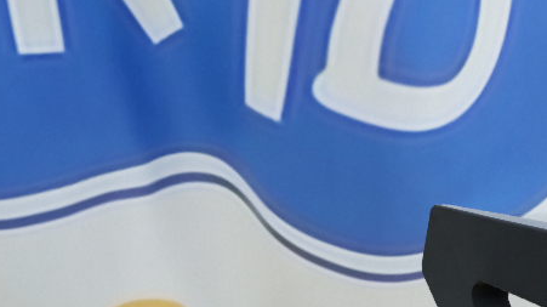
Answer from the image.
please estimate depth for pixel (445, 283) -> 8.3cm
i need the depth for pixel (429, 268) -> 8.8cm
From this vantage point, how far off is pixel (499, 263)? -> 6.9cm
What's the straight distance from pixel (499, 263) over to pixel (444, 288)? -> 1.6cm
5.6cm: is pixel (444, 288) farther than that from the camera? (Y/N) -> Y
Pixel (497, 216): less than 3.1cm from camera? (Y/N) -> N
